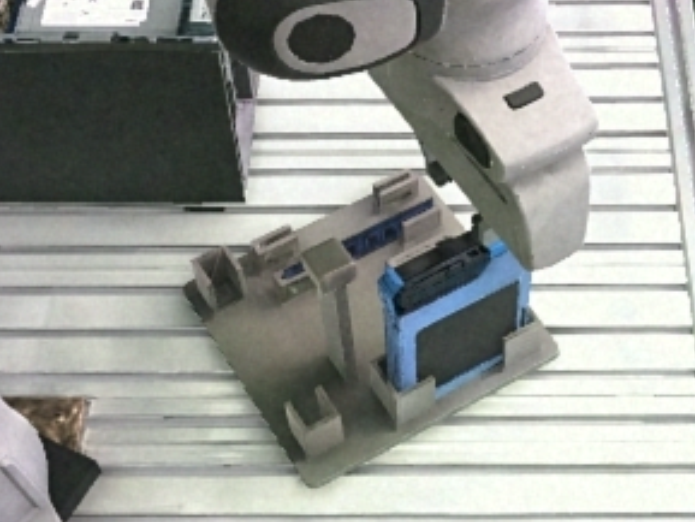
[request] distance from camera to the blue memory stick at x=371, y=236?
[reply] 108.7 cm.
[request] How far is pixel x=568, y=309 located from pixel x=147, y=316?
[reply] 32.7 cm.
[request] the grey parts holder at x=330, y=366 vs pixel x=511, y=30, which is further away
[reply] The grey parts holder at x=330, y=366.
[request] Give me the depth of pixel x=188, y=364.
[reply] 106.1 cm.
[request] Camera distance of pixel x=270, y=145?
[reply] 118.8 cm.
